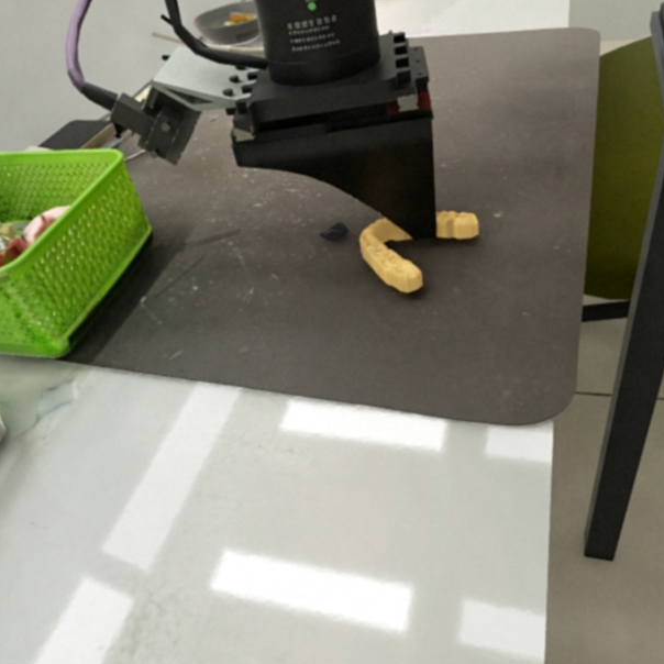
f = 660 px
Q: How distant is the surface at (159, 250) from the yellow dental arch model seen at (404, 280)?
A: 177 mm
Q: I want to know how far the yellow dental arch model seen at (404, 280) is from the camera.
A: It's about 347 mm away.
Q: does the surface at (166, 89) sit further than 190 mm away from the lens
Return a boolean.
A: true
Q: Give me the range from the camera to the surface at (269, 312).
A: Maybe 365 mm.
